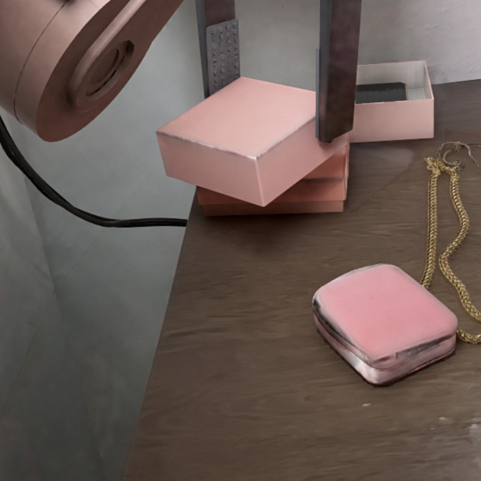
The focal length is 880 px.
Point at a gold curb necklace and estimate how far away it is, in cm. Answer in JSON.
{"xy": [464, 219], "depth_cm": 50.9}
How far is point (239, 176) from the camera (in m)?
0.453
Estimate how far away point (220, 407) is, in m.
0.411
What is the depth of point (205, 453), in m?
0.388
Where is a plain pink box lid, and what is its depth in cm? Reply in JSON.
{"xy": [260, 134], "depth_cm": 45.7}
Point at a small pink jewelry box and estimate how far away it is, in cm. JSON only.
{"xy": [407, 316], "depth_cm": 41.0}
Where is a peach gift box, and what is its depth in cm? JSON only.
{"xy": [319, 207], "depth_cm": 54.0}
